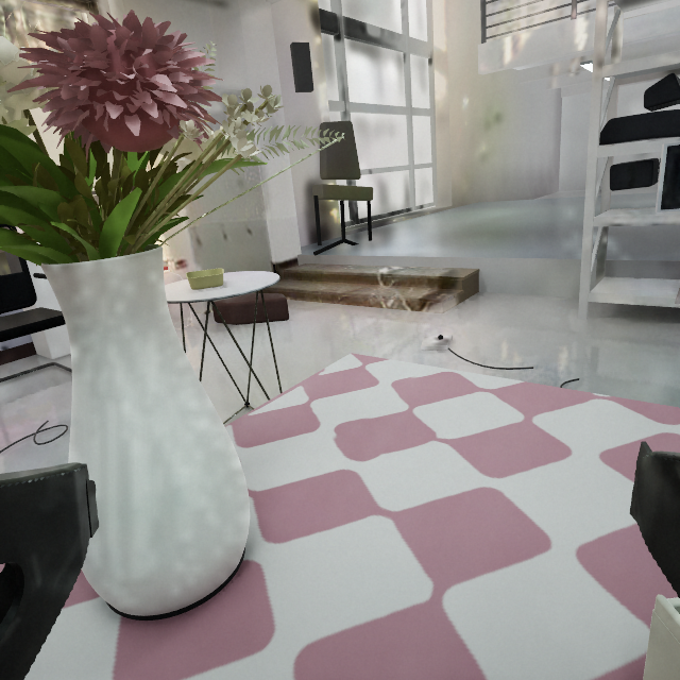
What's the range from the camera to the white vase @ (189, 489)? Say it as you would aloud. Two hundred sixty millimetres.
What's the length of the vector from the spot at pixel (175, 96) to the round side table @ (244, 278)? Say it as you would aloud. One thousand seven hundred ninety-four millimetres.
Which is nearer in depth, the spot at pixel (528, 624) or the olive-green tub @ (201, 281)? The spot at pixel (528, 624).
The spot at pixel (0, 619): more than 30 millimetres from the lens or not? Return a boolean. True
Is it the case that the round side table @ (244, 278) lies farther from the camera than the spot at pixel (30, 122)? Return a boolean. True
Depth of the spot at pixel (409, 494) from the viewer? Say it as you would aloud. Three hundred sixty-four millimetres.
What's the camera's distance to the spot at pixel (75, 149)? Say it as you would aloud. Two hundred nine millimetres.
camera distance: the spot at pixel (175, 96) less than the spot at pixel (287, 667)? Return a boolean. True
